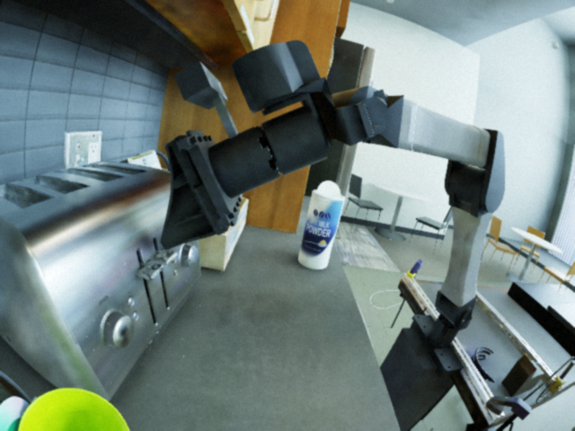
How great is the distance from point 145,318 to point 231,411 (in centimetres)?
14.4

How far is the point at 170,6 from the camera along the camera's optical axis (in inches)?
10.21

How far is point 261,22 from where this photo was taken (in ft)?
1.479

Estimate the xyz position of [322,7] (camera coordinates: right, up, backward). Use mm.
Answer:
(108, 631, -580)

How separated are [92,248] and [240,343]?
0.245m

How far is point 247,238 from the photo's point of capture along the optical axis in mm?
695

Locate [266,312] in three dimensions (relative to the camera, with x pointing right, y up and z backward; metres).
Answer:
(-0.036, -0.167, -0.410)

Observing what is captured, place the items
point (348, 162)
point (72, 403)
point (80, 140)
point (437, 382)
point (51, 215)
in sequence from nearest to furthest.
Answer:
point (72, 403)
point (51, 215)
point (80, 140)
point (437, 382)
point (348, 162)

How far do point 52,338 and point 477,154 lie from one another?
0.501 meters

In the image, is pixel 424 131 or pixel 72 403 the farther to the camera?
pixel 424 131

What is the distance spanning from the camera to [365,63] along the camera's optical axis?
1.165 meters

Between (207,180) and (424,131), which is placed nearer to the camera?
(207,180)

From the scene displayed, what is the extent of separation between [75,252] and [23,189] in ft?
0.469

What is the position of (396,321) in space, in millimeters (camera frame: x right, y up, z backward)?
(856, -835, -1736)

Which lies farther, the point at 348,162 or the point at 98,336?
the point at 348,162

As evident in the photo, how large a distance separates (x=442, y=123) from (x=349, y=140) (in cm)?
14.4

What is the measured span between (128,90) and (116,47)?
0.398 ft

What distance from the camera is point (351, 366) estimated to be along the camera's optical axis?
31.5 centimetres

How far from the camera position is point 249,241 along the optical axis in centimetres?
67.4

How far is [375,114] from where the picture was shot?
0.211m

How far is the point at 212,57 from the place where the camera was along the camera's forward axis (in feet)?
1.788

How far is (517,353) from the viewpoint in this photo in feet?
1.327

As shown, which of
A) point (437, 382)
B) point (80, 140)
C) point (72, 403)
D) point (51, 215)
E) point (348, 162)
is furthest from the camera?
point (348, 162)
